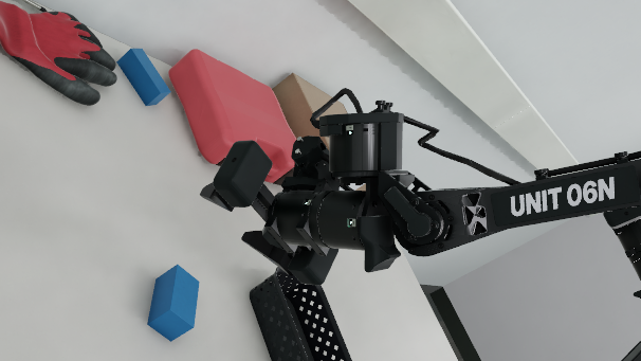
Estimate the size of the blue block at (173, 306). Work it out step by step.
Real span: about 9.4 cm
Opposite edges: (167, 339), (181, 266)
Apparent span = sqrt((181 - 167)^2 + (339 - 266)^2) = 74 px
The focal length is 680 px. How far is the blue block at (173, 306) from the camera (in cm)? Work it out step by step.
Distance from the camera = focal length * real span / apparent span = 680 * 9.4 / 74 = 86.4 cm
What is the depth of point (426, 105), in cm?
180.3
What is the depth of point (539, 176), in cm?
55.2
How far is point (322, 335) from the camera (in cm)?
108.4
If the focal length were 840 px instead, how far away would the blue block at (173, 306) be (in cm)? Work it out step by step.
Distance from the camera = focal length * real span / apparent span = 840 * 9.4 / 74 = 106.7 cm
